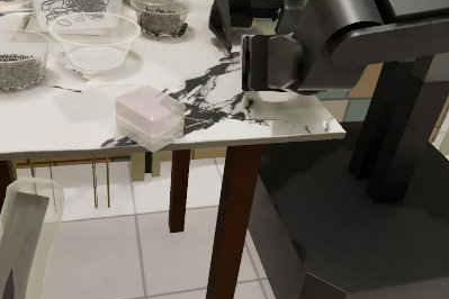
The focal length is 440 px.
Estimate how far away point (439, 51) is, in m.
0.395
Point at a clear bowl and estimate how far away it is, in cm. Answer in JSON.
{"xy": [97, 34], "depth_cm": 65.2}
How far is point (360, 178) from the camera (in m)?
1.197
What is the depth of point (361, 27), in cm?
36.7
